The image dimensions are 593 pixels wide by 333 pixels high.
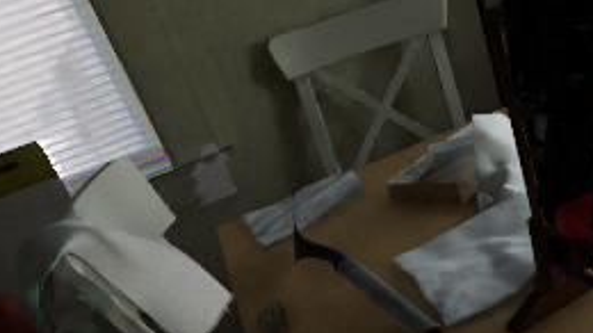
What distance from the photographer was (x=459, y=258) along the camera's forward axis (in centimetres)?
62.4

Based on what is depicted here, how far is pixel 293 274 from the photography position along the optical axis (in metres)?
0.749

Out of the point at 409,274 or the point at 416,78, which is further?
the point at 416,78

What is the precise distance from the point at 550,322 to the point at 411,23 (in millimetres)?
1128

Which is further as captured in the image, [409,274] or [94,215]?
[94,215]

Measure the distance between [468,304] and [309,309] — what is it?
0.184 m

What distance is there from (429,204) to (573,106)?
21.91 inches

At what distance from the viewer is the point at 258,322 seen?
652 millimetres

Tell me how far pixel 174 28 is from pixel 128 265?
1.095 meters

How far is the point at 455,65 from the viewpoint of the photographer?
171.2 centimetres

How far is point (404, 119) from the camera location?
1566 mm

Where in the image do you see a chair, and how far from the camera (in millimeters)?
[334,46], 1564 millimeters

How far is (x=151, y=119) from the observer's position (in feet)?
5.213

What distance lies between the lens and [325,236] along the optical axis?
821 millimetres

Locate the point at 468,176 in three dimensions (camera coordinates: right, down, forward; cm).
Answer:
(21.0, 1.2, 76.2)

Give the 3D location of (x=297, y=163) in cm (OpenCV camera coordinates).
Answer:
(1.1, -0.3, 169.3)

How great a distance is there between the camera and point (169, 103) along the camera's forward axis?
158.9 centimetres

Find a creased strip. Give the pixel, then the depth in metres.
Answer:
(263, 222), 0.931 metres

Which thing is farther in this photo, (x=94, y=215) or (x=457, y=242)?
(x=94, y=215)

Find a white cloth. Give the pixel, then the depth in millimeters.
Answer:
(133,263), 558 millimeters
